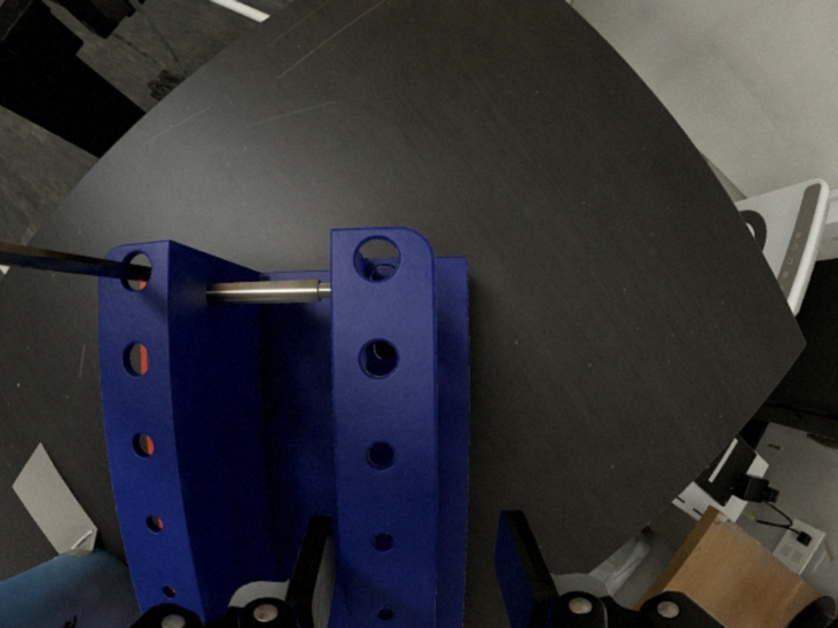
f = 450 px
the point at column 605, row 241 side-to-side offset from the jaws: right: 85 mm
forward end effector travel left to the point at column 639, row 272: 72 mm
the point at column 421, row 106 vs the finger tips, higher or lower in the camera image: higher
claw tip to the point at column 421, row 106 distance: 168 mm
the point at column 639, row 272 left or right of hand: right
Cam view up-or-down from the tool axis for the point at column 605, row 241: up
